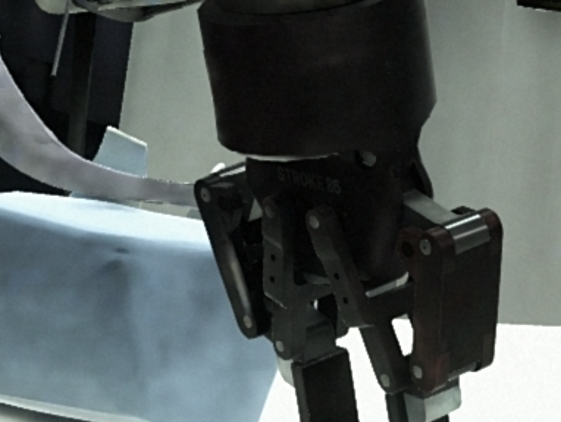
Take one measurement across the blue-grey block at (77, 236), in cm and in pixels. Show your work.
Actual size ≈ 12.6 cm
Opposite edges: (21, 407), (113, 127)
Size in the image = √((113 - 21)² + (407 - 127)²) = 295 px
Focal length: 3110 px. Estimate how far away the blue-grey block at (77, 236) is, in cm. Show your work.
Distance = focal length · actual size / size in the image = 3110 · 12.6 / 295 = 132.8 cm
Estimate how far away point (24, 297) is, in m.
1.27
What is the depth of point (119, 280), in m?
1.22
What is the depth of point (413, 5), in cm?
101.3
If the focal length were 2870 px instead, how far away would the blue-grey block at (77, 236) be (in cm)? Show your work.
Distance = focal length · actual size / size in the image = 2870 · 12.6 / 295 = 122.6 cm
